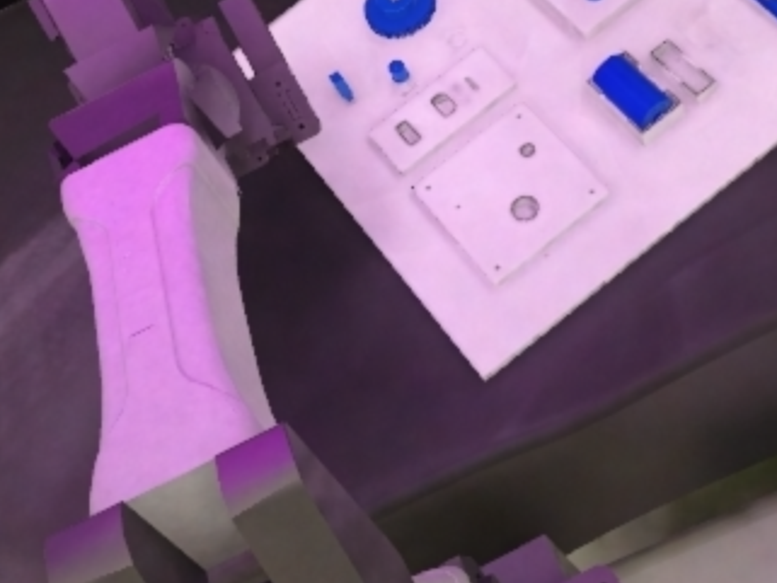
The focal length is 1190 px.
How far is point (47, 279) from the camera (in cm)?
99.8
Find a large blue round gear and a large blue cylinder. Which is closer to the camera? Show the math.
Large blue round gear: pixel (403, 25), depth ~ 99.5 cm
Large blue cylinder: pixel (620, 78), depth ~ 89.0 cm
Comparison: 89.0 < 99.5
Closer: large blue cylinder
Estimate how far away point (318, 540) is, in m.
0.383
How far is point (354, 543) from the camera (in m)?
0.402
